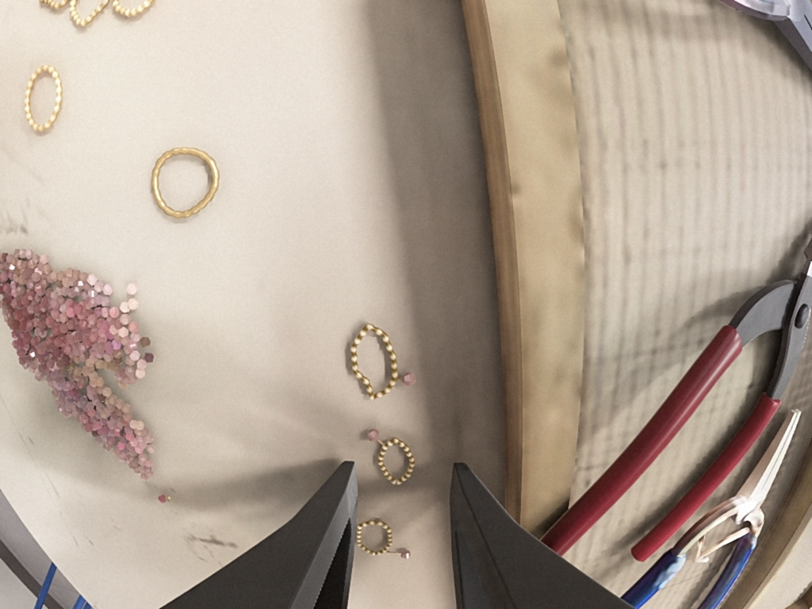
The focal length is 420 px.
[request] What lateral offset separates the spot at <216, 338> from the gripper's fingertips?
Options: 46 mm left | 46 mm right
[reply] 46 mm left
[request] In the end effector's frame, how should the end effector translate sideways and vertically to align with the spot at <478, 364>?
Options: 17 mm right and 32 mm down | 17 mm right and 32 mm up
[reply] 17 mm right and 32 mm up
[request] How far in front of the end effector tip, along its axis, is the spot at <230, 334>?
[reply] 5 mm
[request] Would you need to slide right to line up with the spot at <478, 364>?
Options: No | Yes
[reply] Yes
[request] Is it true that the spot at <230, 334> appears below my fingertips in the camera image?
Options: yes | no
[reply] no
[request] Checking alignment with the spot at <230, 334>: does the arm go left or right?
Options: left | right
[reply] left
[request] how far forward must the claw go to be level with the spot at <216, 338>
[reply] 5 mm
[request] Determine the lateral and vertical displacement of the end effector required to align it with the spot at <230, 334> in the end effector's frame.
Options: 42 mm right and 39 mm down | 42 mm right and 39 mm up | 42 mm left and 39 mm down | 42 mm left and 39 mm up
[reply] 42 mm left and 39 mm up
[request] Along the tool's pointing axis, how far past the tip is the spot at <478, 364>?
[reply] 5 mm
